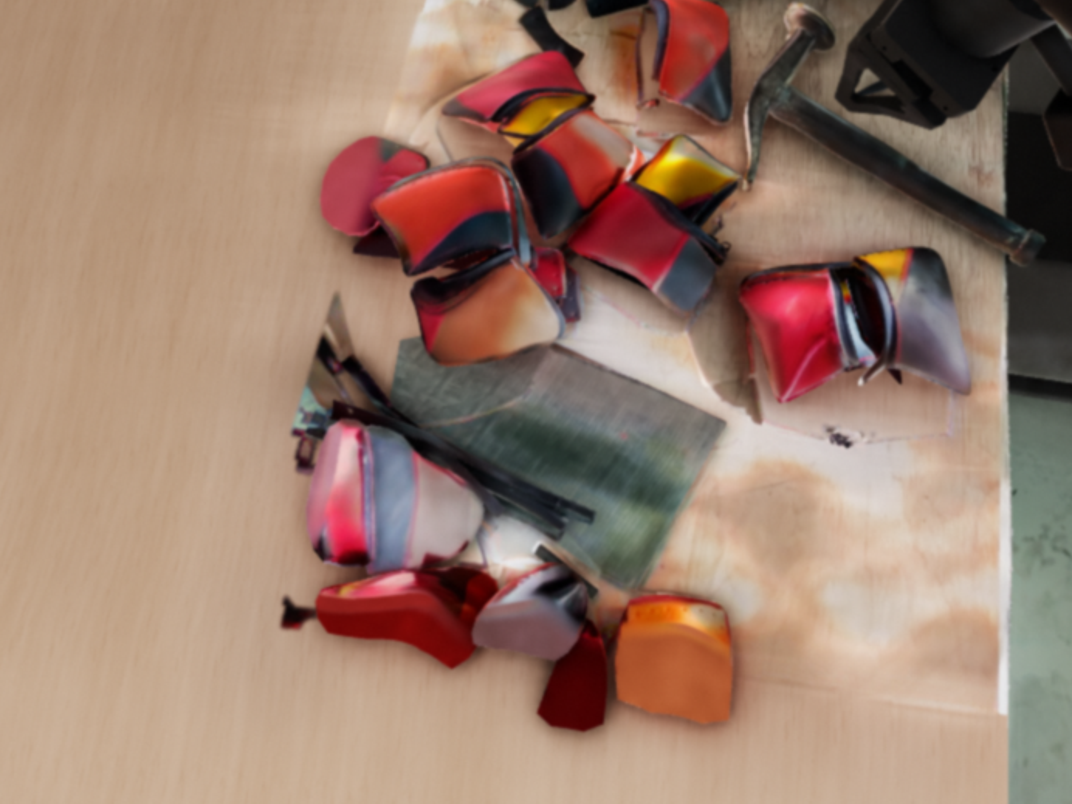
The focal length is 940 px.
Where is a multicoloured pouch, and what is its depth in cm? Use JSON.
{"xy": [817, 305], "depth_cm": 60.3}
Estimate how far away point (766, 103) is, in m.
0.67
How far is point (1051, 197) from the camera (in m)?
1.19
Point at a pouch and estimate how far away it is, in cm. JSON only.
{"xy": [908, 307], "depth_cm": 59.8}
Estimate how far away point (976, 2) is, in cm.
45.0
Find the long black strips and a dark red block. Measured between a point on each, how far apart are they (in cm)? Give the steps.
Long black strips: at (434, 448), depth ≈ 63.8 cm
Dark red block: at (569, 694), depth ≈ 59.1 cm
Gap in the image plane ≈ 17.5 cm
Depth gap = 63.8 − 59.1 = 4.7 cm
Distance = √(gap in the image plane² + depth gap²) = √(17.5² + 4.7²) = 18.1 cm
